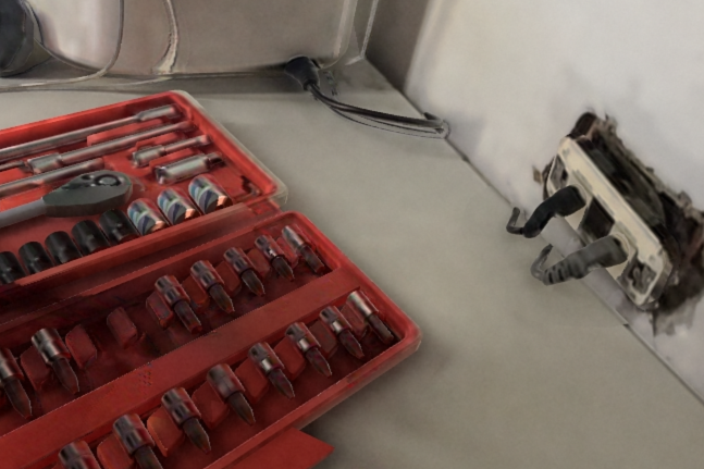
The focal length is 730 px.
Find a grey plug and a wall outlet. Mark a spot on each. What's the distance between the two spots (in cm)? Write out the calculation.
Grey plug: pixel (592, 254), depth ~ 47.3 cm
Wall outlet: pixel (579, 167), depth ~ 50.0 cm
Gap in the image plane ~ 5.8 cm
Depth gap = 50.0 - 47.3 = 2.7 cm
Total distance = sqrt(gap in the image plane**2 + depth gap**2) = sqrt(5.8**2 + 2.7**2) = 6.4 cm
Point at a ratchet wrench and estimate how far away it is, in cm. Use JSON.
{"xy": [82, 200], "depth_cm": 41.5}
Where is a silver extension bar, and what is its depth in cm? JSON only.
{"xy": [47, 164], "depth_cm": 43.6}
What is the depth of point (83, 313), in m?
0.376
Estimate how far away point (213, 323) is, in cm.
39.9
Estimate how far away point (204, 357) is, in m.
0.371
